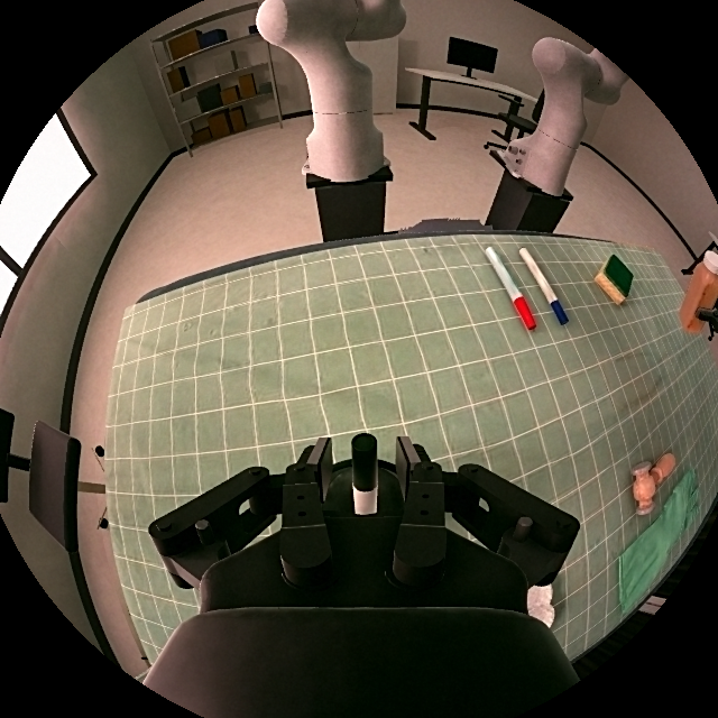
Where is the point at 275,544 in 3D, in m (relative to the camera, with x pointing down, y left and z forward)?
(0.052, 0.023, 0.060)

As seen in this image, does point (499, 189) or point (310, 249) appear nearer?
point (310, 249)

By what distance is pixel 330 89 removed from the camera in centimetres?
27.2

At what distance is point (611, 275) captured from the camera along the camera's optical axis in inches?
12.51

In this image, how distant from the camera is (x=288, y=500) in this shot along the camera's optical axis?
7.4 centimetres

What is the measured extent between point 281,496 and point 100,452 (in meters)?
1.556

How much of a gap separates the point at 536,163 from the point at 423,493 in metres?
0.718

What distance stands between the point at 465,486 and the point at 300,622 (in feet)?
0.303

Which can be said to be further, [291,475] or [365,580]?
[291,475]

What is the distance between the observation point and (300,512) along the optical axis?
0.069 meters

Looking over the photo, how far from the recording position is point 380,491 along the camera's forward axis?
23.7 centimetres

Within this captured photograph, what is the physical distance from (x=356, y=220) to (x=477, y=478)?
56.0cm

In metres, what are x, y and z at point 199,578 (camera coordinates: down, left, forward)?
(0.060, 0.044, 0.047)

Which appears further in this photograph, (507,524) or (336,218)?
(336,218)

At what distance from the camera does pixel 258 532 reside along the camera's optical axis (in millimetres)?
90

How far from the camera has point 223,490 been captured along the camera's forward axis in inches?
3.29

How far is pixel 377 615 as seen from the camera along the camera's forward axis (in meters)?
0.020
